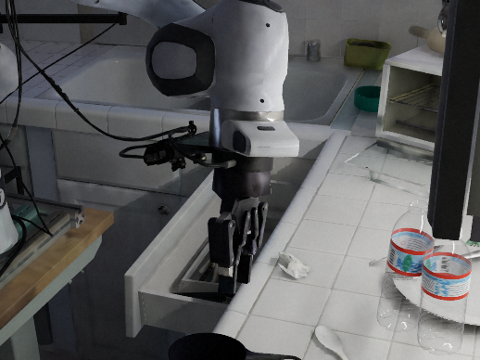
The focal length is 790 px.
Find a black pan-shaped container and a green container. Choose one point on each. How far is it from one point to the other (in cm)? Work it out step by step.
Black pan-shaped container: at (196, 357), depth ≈ 104.2 cm
Green container: at (355, 54), depth ≈ 230.1 cm
Difference in the image plane ≈ 81.0 cm
Depth difference = 230.1 - 104.2 = 125.9 cm
Straight-line distance = √(difference in the image plane² + depth difference²) = √(81.0² + 125.9²) = 149.7 cm
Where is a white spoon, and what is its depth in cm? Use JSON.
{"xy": [327, 340], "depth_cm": 115.2}
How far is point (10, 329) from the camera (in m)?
1.517
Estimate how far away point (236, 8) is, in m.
0.899
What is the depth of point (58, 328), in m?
2.518
